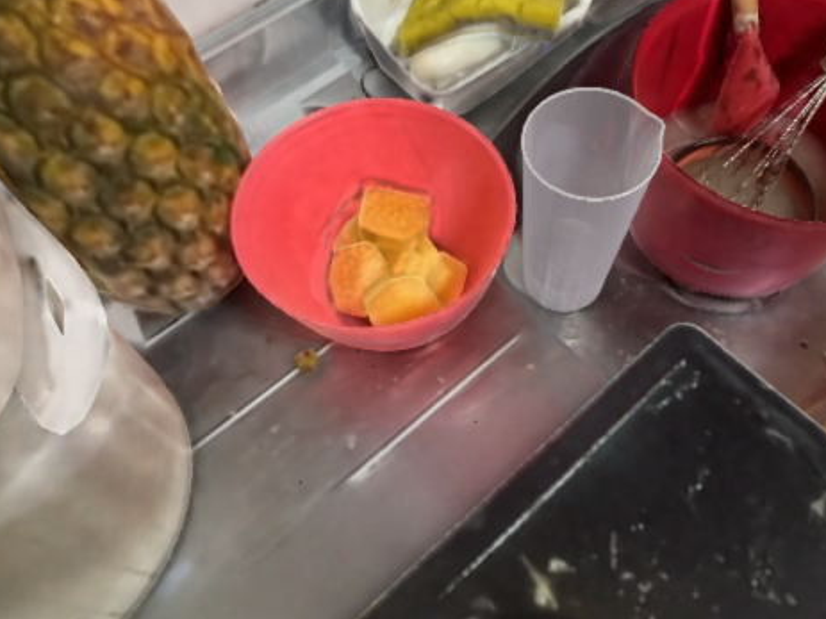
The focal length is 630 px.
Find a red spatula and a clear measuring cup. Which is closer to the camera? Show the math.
Red spatula: at (739, 107), depth ≈ 49.2 cm
Clear measuring cup: at (614, 141), depth ≈ 42.2 cm
Depths: 42.2 < 49.2
Answer: clear measuring cup
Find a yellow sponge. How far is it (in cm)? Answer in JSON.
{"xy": [443, 4], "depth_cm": 41.5}
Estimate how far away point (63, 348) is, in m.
0.218
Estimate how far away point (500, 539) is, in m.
0.302
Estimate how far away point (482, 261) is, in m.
0.354
